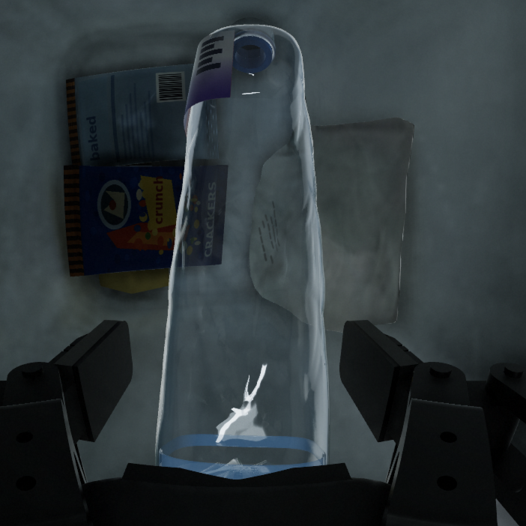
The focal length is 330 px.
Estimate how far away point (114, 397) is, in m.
0.087
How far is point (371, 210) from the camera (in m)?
0.131
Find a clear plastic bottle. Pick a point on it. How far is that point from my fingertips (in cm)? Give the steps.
Where the fingertips would meet: at (236, 349), depth ≈ 10.5 cm
Clear plastic bottle: at (246, 124), depth ≈ 12.3 cm
Ahead = object depth - fingertip depth = 12.3 - 10.5 = 1.8 cm
Right of the fingertips ≈ 0.4 cm
Down from the fingertips ≈ -8.3 cm
Distance = √(ahead² + right² + down²) = √(1.8² + 0.4² + (-8.3)²) = 8.5 cm
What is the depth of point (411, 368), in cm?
6.6
